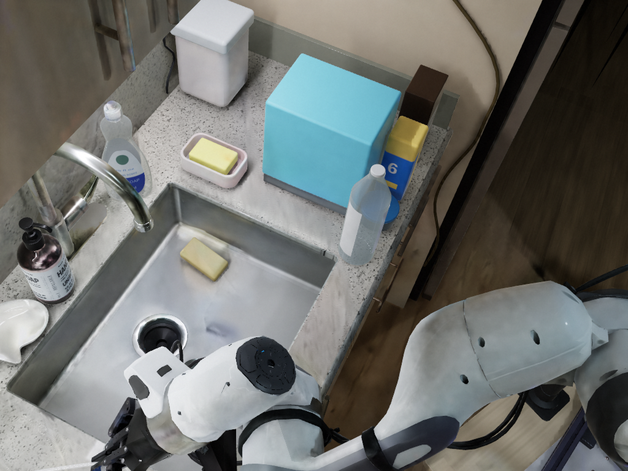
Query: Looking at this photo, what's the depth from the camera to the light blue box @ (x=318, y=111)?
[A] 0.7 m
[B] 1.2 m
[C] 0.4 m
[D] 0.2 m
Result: B
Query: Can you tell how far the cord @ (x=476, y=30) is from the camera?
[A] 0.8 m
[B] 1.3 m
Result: B
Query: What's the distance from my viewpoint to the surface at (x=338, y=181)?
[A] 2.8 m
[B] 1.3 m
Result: B
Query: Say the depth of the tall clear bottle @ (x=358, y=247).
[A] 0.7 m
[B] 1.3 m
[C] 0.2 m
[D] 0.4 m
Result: B
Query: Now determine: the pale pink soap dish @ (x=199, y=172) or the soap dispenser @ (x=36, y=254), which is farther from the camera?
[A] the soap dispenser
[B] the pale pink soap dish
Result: B
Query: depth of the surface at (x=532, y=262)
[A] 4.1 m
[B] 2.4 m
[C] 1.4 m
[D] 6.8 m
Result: B
